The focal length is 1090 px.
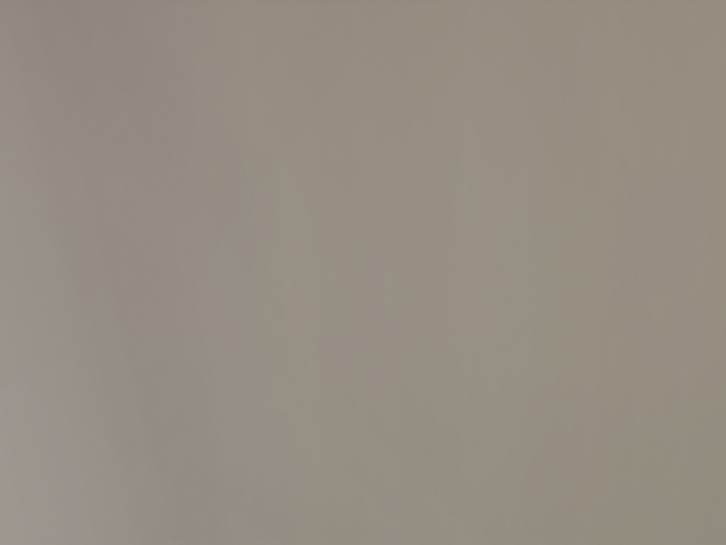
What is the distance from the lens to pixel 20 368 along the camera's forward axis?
0.079 feet

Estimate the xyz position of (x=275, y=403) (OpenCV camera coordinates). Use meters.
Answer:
(-0.002, 0.003, 0.024)

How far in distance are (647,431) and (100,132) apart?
1.4 centimetres

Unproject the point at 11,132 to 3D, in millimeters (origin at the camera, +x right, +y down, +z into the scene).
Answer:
(-7, -3, 21)

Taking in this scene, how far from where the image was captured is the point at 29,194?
0.022m

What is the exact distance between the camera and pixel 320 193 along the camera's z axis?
0.070ft

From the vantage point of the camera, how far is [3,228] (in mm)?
23

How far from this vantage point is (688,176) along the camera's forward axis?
0.022m

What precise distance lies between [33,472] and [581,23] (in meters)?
0.016

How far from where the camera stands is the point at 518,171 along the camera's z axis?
0.84 inches

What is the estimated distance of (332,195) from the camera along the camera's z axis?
21 mm

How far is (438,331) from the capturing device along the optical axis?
0.023 meters

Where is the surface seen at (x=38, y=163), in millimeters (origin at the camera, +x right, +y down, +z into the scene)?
(-6, -2, 22)

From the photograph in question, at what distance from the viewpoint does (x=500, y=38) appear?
0.020 m
